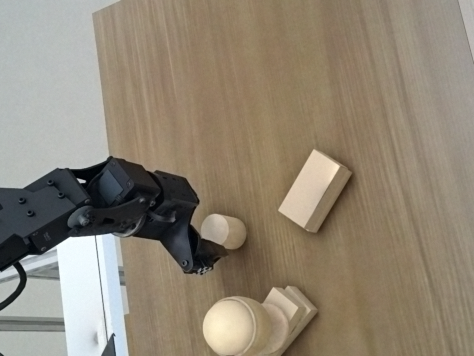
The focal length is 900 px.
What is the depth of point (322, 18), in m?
0.795
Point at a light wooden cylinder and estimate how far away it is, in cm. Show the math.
Position in the image: (227, 230)
Edge pixels: (201, 225), (246, 237)
Apparent size = sqrt((246 - 201)**2 + (237 - 225)**2) = 47 px
Real size ~ 4.2 cm
Depth = focal length * real size / apparent size = 900 * 4.2 / 47 = 80.4 cm
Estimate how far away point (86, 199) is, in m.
0.605
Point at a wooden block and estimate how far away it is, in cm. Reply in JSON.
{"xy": [283, 301], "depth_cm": 74.0}
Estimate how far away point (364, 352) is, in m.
0.728
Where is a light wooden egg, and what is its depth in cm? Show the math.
Position in the image: (236, 325)
Edge pixels: (202, 327), (253, 327)
Apparent size = 253 - 202 = 51 px
Real size ~ 3.9 cm
Depth = focal length * real size / apparent size = 900 * 3.9 / 51 = 68.8 cm
